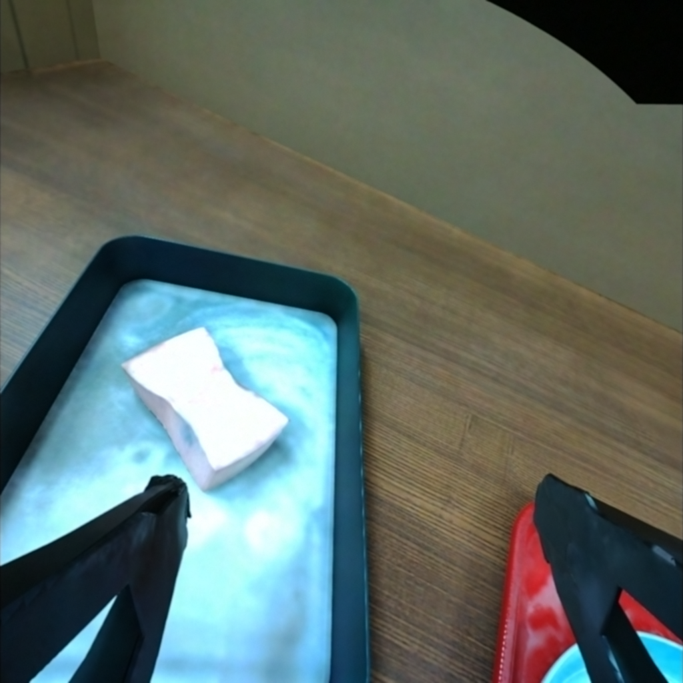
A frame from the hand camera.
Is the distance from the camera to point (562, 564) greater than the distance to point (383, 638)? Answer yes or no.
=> No
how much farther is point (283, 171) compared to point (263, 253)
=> Approximately 116 millimeters
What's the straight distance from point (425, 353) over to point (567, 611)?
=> Approximately 274 millimeters
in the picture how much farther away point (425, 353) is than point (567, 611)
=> Approximately 269 millimeters
